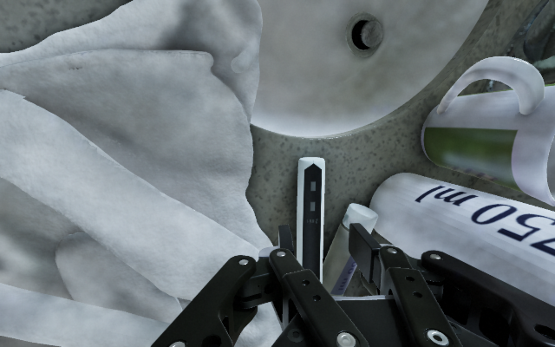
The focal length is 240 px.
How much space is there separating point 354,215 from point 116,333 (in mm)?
193

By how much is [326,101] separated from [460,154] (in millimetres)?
191

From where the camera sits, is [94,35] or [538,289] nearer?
[538,289]

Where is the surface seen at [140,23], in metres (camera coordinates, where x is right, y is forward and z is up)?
(-0.093, 0.165, 0.102)

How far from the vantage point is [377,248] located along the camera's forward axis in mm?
131

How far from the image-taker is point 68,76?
0.150 metres

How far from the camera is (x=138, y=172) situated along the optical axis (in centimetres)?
18.2

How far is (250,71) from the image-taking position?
0.190m

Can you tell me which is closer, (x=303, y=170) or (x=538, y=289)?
(x=538, y=289)

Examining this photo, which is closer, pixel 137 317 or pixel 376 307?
pixel 376 307

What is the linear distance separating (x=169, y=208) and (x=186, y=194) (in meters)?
0.046

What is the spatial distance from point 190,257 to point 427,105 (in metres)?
0.259

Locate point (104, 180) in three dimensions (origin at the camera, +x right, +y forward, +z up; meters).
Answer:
(-0.101, 0.142, -0.004)

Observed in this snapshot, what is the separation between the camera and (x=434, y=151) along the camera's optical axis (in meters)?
0.238

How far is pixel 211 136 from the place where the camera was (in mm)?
184

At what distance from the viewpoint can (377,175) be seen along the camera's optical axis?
0.252 m

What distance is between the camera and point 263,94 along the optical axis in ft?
1.055
